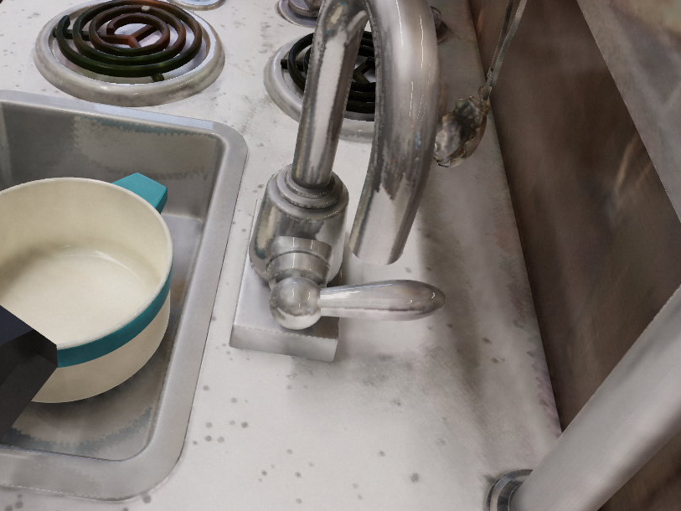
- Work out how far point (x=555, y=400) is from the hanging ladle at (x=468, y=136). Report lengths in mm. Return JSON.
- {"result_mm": 137}
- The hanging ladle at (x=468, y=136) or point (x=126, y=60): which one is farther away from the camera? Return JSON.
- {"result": "point (x=126, y=60)"}
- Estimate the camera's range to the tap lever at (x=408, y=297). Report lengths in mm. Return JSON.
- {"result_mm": 297}
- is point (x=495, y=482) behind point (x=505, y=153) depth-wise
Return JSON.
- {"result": false}
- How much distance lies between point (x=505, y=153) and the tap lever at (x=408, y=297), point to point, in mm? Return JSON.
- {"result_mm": 215}
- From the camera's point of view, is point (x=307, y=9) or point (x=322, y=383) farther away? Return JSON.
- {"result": "point (x=307, y=9)"}
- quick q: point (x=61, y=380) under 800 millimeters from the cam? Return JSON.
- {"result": true}
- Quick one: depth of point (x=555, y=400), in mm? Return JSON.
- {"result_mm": 350}
